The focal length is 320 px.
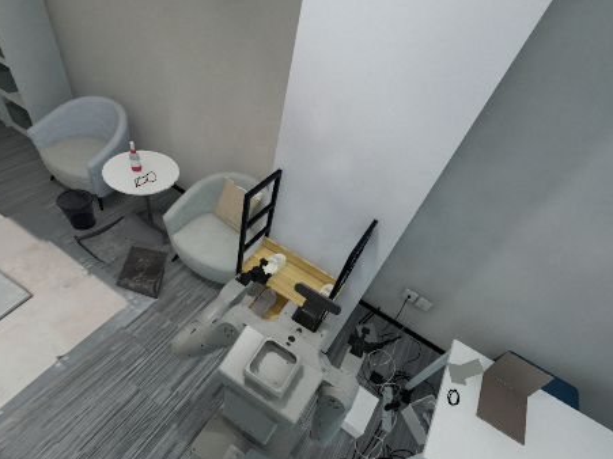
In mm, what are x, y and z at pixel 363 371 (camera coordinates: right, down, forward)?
(453, 1149, 2546)

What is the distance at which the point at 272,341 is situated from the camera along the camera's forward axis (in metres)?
0.917

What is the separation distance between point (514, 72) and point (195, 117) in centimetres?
229.2

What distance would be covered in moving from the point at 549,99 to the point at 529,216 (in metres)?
0.621

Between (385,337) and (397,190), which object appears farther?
(385,337)

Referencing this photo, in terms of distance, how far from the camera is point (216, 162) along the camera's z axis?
300.3cm

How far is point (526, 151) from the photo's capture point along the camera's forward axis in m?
1.782

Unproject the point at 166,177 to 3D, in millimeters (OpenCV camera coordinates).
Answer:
(-1196, -435, 2730)

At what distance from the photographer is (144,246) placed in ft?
9.575

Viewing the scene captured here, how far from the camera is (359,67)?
1.299 m

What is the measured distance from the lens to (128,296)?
2526 millimetres

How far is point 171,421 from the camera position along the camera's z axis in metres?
1.975

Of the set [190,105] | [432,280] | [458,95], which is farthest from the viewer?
[190,105]

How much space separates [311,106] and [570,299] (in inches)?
76.61

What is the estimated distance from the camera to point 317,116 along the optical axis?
1486mm

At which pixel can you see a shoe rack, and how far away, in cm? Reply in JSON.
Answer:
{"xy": [288, 272], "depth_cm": 199.4}

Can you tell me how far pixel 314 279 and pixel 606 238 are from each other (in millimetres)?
1558

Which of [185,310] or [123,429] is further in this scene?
[185,310]
